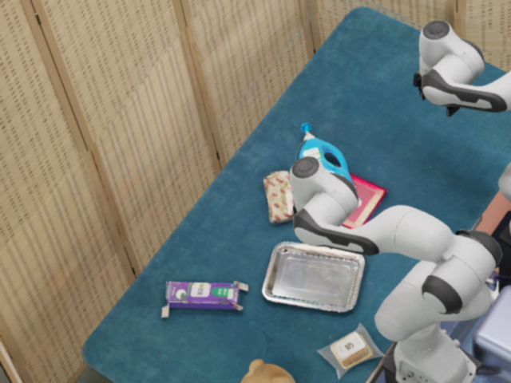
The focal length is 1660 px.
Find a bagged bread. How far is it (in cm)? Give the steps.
Pixel: (336, 353)
Edges: (332, 365), (371, 339)
Apparent span = √((371 − 332)² + (365 − 339)²) = 47 px
Physical span ≈ 12.9 cm
Distance from the camera = focal length × physical span ÷ apparent span = 1660 × 12.9 ÷ 47 = 455.6 cm
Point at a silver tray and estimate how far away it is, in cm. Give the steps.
Pixel: (306, 264)
Edges: (267, 269), (360, 284)
Apparent span = √((360 − 267)² + (284 − 269)²) = 94 px
Physical span ≈ 26.3 cm
Distance from the camera = focal length × physical span ÷ apparent span = 1660 × 26.3 ÷ 94 = 464.4 cm
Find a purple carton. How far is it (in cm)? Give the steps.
Pixel: (200, 297)
Edges: (166, 299), (239, 298)
Apparent span = √((239 − 166)² + (299 − 298)²) = 73 px
Physical span ≈ 20.0 cm
Distance from the camera = focal length × physical span ÷ apparent span = 1660 × 20.0 ÷ 73 = 454.8 cm
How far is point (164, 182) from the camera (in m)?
5.18
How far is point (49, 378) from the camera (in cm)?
510.9
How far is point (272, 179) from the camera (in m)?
4.73
